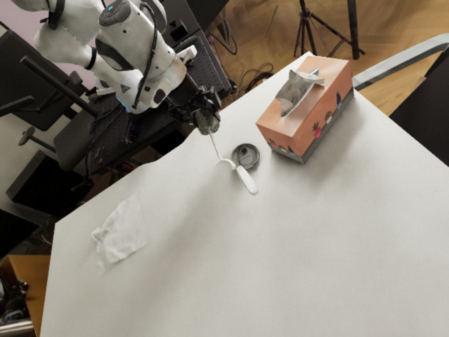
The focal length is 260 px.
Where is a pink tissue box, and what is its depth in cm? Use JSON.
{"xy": [309, 121], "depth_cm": 59.9}
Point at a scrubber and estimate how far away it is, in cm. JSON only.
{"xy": [204, 126], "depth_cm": 70.0}
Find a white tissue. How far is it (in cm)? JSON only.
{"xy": [296, 76], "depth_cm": 57.9}
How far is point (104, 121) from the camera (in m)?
1.26
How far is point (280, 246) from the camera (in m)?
0.60
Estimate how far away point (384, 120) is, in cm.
62.5
